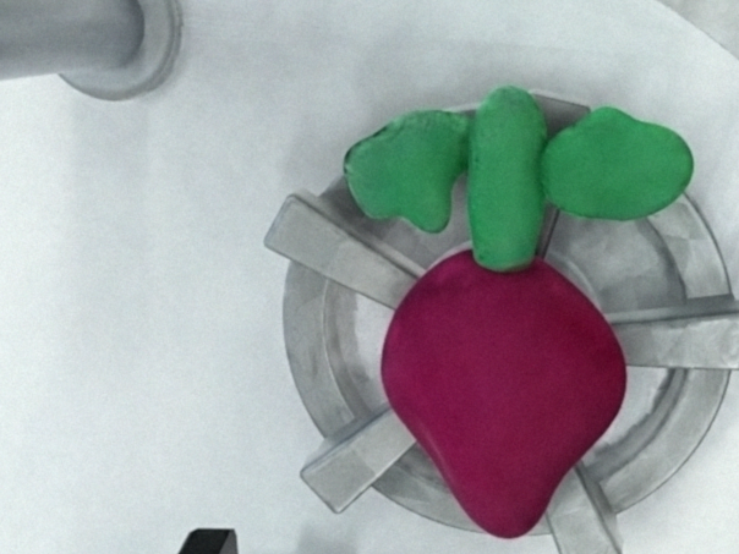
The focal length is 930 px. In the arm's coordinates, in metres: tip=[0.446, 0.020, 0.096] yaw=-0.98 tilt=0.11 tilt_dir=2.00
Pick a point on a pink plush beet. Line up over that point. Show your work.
Pink plush beet: pixel (452, 367)
Where the gripper would land: (518, 406)
Offset right in the picture ≈ -0.017 m
Offset up in the picture ≈ 0.008 m
Picture right, in the arm's axes = (cos(yaw), sin(yaw)) = (cos(-0.98), sin(-0.98)) = (0.557, -0.830)
Picture up, in the arm's axes = (-sin(yaw), cos(yaw)) = (0.830, 0.557)
Move = offset right · picture right + offset up · picture up = -0.017 · (0.557, -0.830) + 0.008 · (0.830, 0.557) = (-0.003, 0.019) m
New position = tip + move = (0.446, 0.020) + (-0.003, 0.019) = (0.443, 0.039) m
Length of the move = √((-0.003)² + 0.019²) = 0.019 m
Lined up to begin with (within 0.02 m)? 0.019 < 0.02, so yes
